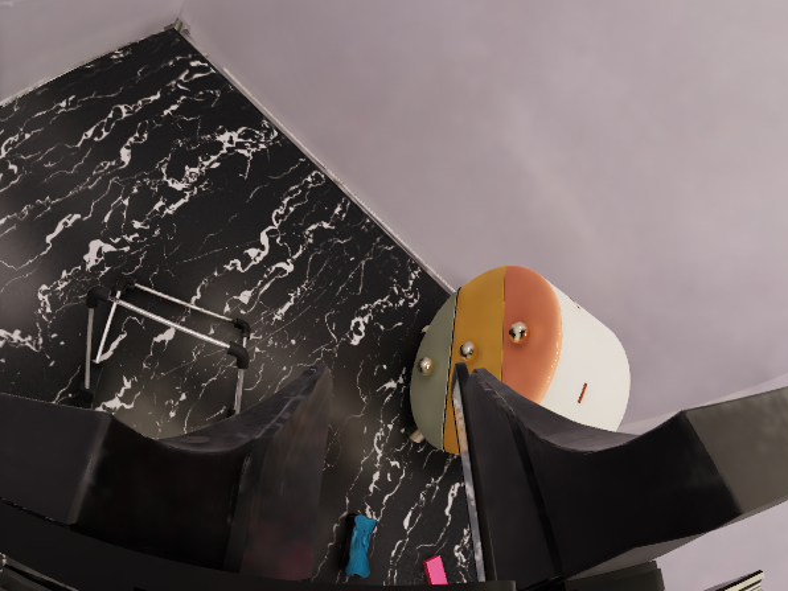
**Is the easel at column 91, row 385 at a distance of less than 7 inches from the tips of the gripper fingers?
a: No b: Yes**
a

**Robot self-check: advance 13 inches in gripper direction; still short of pixel column 195, row 274?
a: Yes b: No**
b

**After going 20 inches forward, am I still short of pixel column 501, row 292?
a: Yes b: No**
b

**teleop check: sideways distance from claw to pixel column 501, row 292?
a: 4 inches to the left b: 4 inches to the right**
b

